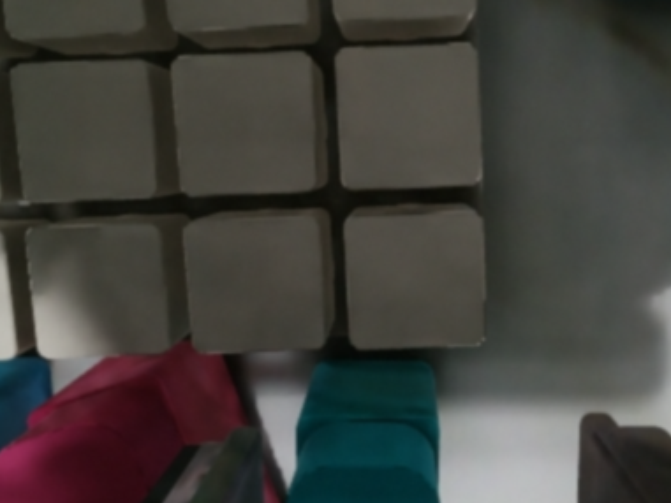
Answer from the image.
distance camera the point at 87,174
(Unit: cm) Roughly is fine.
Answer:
13 cm.
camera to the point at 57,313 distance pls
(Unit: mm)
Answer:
135 mm.
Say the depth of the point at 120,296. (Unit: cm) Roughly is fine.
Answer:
13 cm.
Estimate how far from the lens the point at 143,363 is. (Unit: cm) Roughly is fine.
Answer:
15 cm.
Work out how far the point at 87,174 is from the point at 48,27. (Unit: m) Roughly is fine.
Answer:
0.03 m.
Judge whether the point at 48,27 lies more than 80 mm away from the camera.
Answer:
Yep.
